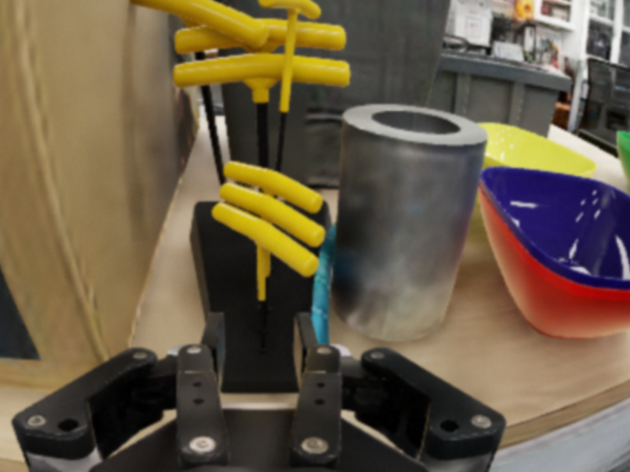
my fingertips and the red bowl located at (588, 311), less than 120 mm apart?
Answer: no
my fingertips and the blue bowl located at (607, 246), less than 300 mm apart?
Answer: no
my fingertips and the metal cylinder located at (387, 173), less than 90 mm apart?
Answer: no
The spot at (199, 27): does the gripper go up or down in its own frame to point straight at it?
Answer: up
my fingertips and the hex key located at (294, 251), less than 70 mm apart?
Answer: yes
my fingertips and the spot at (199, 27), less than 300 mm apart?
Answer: yes
